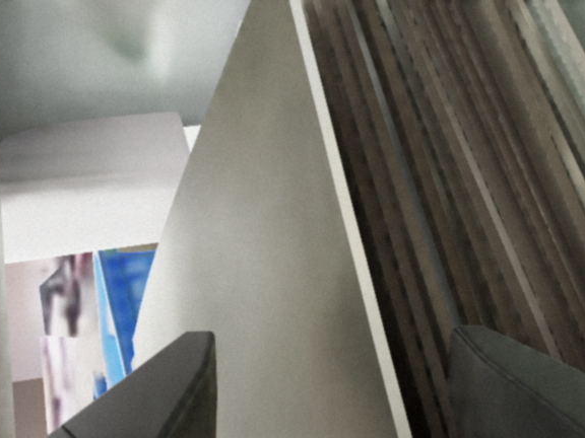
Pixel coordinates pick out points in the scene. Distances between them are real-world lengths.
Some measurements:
| est. distance point <151, 437> to point <105, 179> | 25.7 cm |
| est. distance point <206, 120> to point <382, 88> | 4.9 cm |
| est. distance point <23, 208> to point <453, 277> | 22.1 cm |
